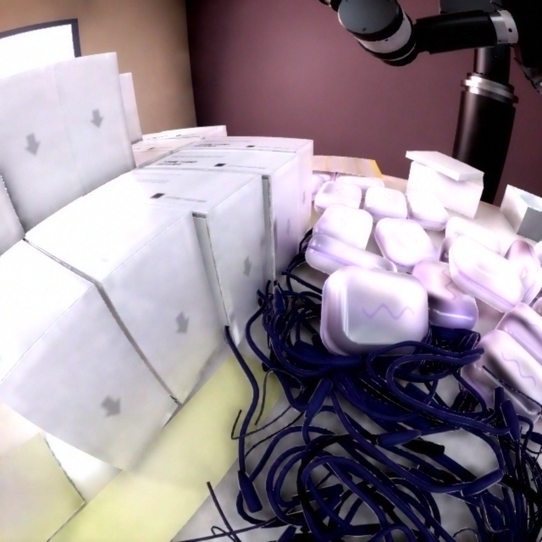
[INFO] d(the dark blue cable at (310, 510), the white box at (131, 259)) (mm): 106
[INFO] the white box at (131, 259) depth value (mm): 78
[INFO] camera range to the dark blue cable at (310, 510) (mm): 66
